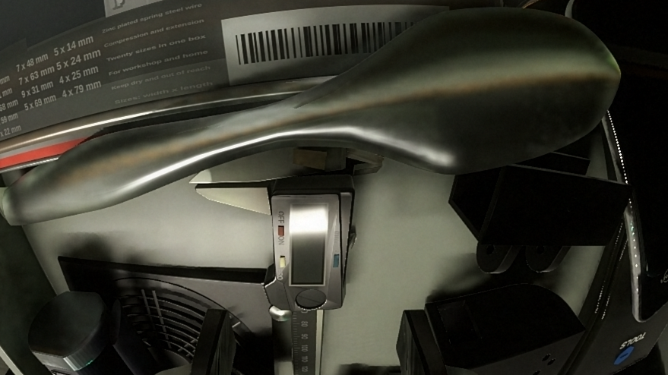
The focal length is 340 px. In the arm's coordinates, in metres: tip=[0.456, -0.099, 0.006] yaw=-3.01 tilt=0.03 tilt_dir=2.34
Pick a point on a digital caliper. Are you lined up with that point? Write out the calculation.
Digital caliper: pixel (315, 256)
Where the gripper would land: (315, 276)
Gap right in the image: about 0.000 m
Gap up in the image: about 0.011 m
Image right, in the arm's axes = (cos(yaw), sin(yaw)) = (cos(-3.01), sin(-3.01)) = (-0.991, -0.131)
Image up, in the arm's axes = (-sin(yaw), cos(yaw)) = (0.131, -0.991)
Move = gap right * image right + gap up * image up = 0.000 * (-0.991, -0.131) + 0.011 * (0.131, -0.991) = (0.001, -0.011) m
New position = tip + move = (0.456, -0.099) + (0.001, -0.011) = (0.457, -0.110) m
Length of the move = sqrt(0.001^2 + (-0.011)^2) = 0.011 m
Lined up (within 0.02 m)? 0.011 < 0.02, so yes
